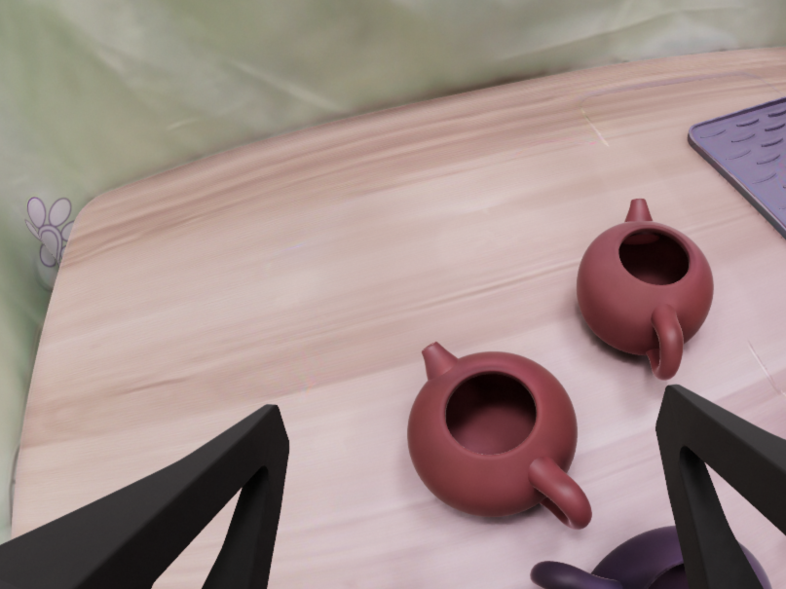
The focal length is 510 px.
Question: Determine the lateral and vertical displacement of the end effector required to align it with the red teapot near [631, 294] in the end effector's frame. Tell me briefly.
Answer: You'd move 9cm to the right and 4cm down.

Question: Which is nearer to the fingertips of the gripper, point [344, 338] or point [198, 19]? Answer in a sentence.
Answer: Of point [344, 338] and point [198, 19], the one with less distance to the fingertips is point [344, 338].

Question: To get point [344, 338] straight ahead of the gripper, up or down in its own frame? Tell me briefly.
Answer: It's down.

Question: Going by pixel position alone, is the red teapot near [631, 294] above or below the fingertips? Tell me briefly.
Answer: In the image, the red teapot near [631, 294] is above the fingertips.

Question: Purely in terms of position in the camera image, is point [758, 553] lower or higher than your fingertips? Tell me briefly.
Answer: In the camera image, point [758, 553] appears lower than the fingertips.

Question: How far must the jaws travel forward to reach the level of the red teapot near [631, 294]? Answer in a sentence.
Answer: Projected onto the approach axis, the distance from the fingertips to the red teapot near [631, 294] comes to 14cm.

